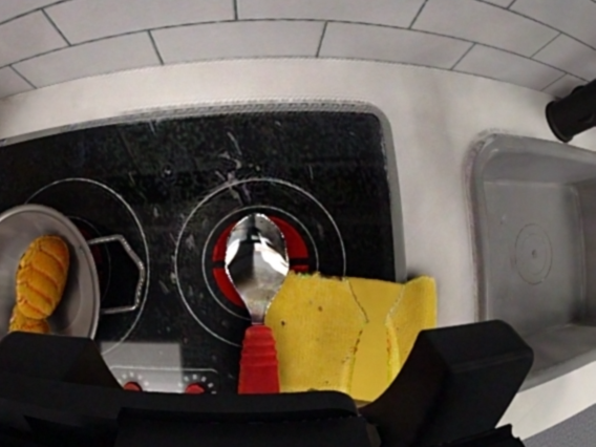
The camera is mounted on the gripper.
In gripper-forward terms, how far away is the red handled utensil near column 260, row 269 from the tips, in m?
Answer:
0.045 m more.
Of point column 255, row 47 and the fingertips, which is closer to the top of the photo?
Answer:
Point column 255, row 47 is nearer the top of the photo than the fingertips.
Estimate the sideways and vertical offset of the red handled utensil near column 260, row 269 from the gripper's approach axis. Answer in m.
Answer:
You'd move 0.001 m right and 0.045 m up.
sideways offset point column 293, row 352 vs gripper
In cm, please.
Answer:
Maybe 1.8 cm right.
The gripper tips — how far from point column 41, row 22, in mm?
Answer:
It's 225 mm.
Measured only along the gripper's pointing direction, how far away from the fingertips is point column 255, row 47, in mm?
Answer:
Point column 255, row 47 is 107 mm ahead.
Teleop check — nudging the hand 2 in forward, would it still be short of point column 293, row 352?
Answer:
No
